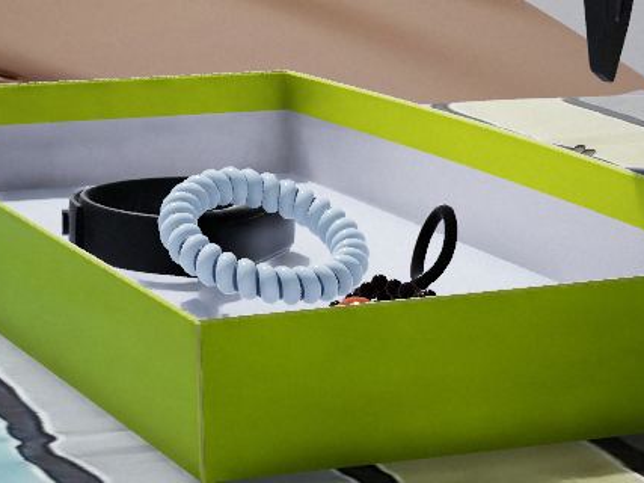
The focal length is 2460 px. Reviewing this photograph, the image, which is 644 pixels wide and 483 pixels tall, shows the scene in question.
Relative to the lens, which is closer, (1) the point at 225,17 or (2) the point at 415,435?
(2) the point at 415,435

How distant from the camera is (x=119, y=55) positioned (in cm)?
131.5

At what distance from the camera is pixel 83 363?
1.701ft

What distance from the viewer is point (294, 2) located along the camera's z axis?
4.916 feet

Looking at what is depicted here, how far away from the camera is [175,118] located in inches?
29.66

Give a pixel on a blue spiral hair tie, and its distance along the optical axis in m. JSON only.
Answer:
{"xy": [325, 283], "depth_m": 0.590}

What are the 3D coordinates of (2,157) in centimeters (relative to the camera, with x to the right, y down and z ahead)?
(-9.5, -2.5, 73.0)

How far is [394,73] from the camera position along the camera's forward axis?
138.6 centimetres

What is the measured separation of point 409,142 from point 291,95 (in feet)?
0.229

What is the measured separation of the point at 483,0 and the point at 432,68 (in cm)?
23.3

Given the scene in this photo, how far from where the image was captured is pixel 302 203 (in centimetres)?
62.0

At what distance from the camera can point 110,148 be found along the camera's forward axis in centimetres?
74.5

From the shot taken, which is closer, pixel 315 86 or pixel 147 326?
pixel 147 326

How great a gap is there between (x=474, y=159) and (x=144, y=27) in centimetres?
72.1

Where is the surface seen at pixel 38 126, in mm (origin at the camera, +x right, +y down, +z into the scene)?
(-85, -34, 734)

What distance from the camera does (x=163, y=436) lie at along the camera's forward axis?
48.0cm

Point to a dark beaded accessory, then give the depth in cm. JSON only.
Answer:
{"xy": [370, 295], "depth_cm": 55.2}

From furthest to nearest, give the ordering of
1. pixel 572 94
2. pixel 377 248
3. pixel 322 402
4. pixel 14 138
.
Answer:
pixel 572 94 → pixel 14 138 → pixel 377 248 → pixel 322 402

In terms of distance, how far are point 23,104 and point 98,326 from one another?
0.235 metres
